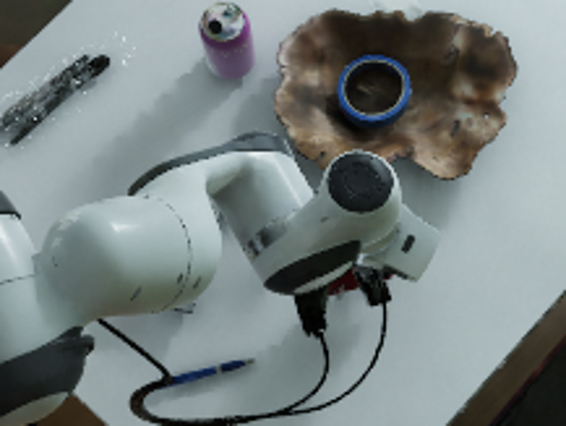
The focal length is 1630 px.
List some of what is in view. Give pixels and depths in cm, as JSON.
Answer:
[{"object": "brown wooden dish", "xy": [449, 66], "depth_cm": 210.5}]

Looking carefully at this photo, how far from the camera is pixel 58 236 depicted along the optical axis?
56.62 inches

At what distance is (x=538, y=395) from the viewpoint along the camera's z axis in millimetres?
2214

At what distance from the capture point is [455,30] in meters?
2.105

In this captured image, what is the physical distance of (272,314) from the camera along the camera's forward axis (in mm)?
2056

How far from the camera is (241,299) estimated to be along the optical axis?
2.065 m

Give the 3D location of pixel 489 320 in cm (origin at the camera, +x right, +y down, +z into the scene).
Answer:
(25.8, 13.4, 203.5)

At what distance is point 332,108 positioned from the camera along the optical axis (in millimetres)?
2115

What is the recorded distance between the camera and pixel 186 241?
58.78 inches

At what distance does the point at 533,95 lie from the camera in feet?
6.974
